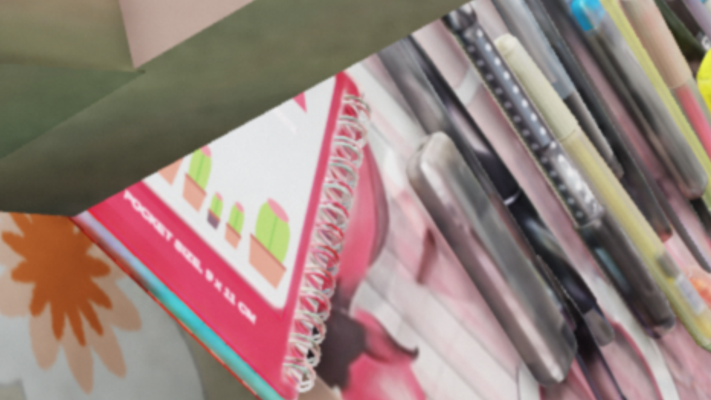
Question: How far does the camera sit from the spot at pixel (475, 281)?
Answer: 861 mm

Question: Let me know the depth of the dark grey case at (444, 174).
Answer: 851 mm

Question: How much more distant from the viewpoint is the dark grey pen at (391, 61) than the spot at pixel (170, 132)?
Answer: 265 mm

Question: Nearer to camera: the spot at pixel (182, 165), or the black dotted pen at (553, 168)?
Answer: the spot at pixel (182, 165)

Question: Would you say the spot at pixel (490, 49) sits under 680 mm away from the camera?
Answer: no

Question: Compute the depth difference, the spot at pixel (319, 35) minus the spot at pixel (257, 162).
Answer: -221 mm

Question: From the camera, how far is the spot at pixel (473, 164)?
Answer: 868 mm

